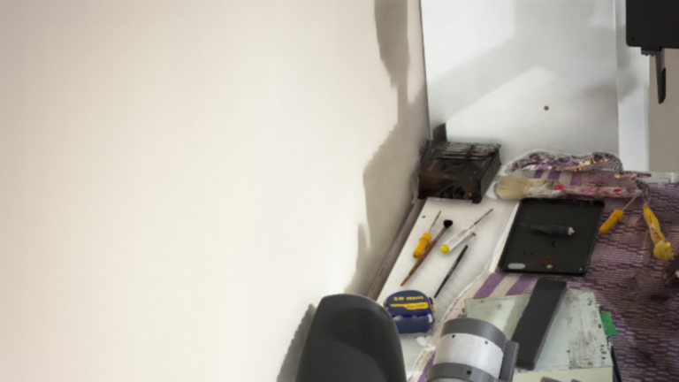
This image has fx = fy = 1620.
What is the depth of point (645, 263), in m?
2.178
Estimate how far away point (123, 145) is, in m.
1.425
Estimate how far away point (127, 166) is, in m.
1.436
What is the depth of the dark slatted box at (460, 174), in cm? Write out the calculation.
Actual size ≈ 11.3 cm
Edges: (420, 171), (494, 177)
Size in the image = √((494 - 420)² + (177 - 171)²) = 74 px
Depth = focal length × actual size / size in the image = 1620 × 11.3 / 74 = 247.4 cm
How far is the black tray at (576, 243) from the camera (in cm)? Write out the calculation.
Actual size ≈ 12.1 cm
Edges: (508, 234), (595, 239)
Size in the image = √((595 - 508)² + (239 - 234)²) = 87 px
Depth = focal length × actual size / size in the image = 1620 × 12.1 / 87 = 225.3 cm
